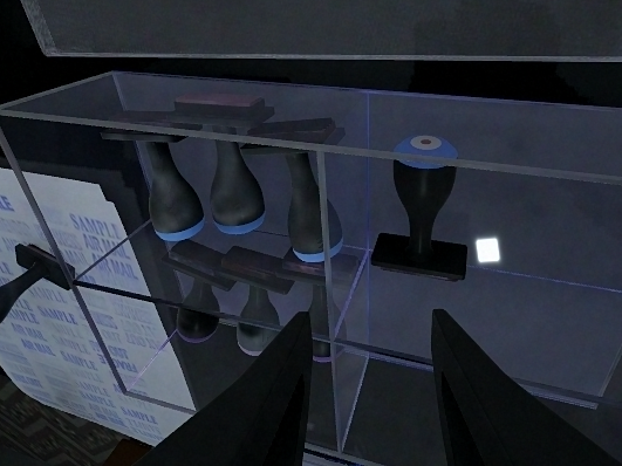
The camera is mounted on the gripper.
**Distance of pixel (170, 223) relative to pixel (284, 423)?
a) 25.5 centimetres b) 12.1 centimetres**
b

**Would you say the black stamp @ (428, 200) is behind the blue topped stamp @ (173, 212), depth-wise, from the camera's view?
a) Yes b) No**
b

**How far does pixel (227, 395) lie from the point of view of this shot?
a) 7.5 centimetres b) 3.8 centimetres**
a

